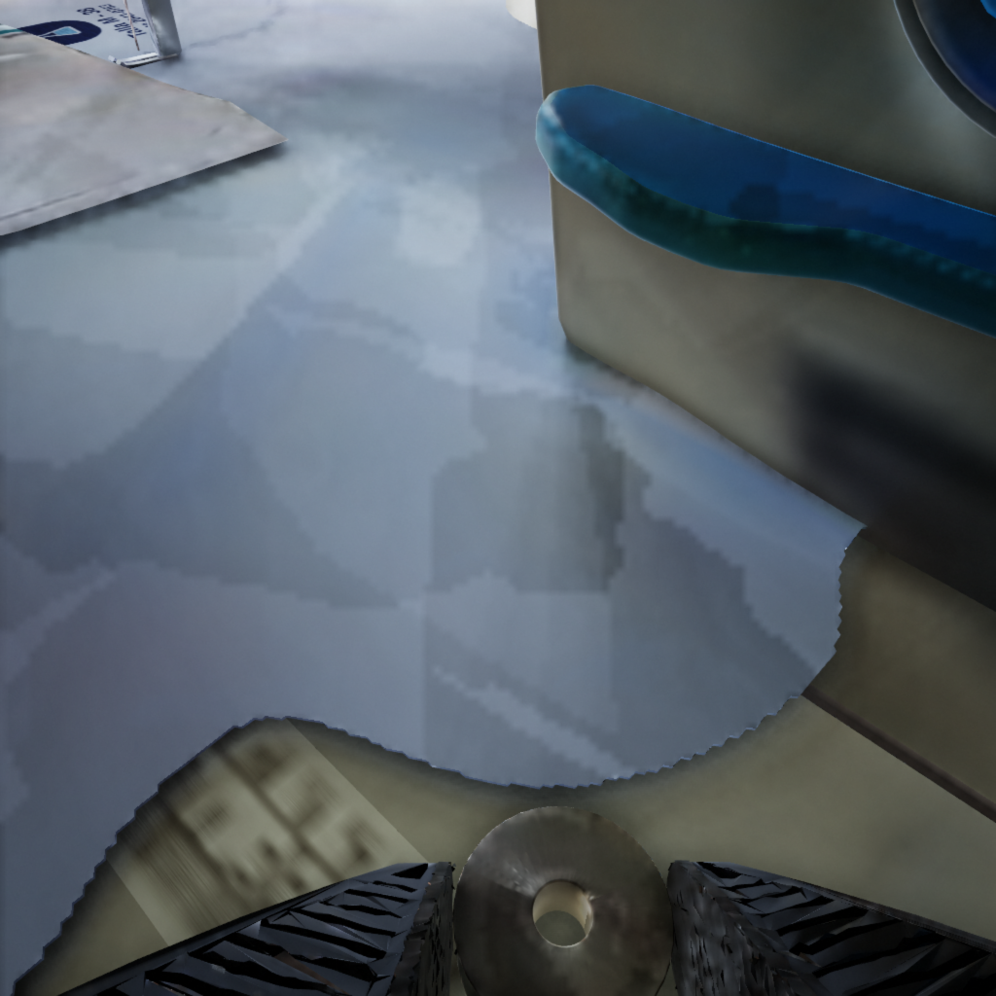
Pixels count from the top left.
how much up/down does the arm need to go, in the tool frame, to face the large white pocket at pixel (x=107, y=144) straight on
15.6 cm up
How far forward, along the gripper's axis, is the large white pocket from the tips of the jaws?
approximately 19.4 cm
Which way, and how far, should the hand shift sideways to be centered on the large white pocket?
13.9 cm to the left
